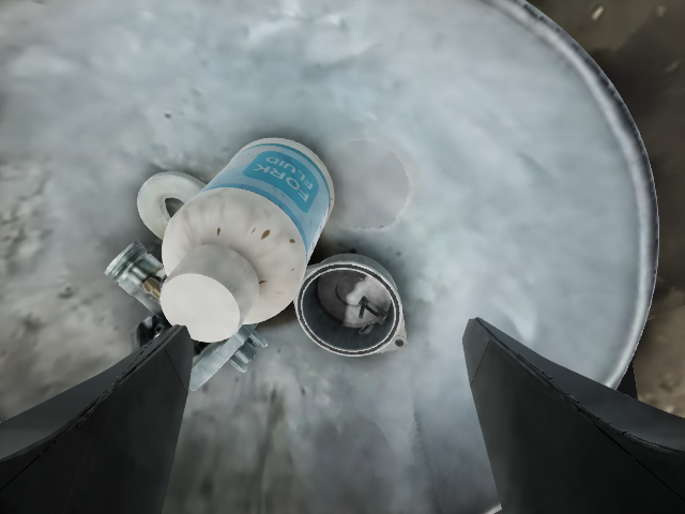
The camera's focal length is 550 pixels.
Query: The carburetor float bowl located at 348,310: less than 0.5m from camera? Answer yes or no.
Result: yes
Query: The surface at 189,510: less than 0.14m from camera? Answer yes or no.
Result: no
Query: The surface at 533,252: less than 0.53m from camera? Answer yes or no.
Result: yes
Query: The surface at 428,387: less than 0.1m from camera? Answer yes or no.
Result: no
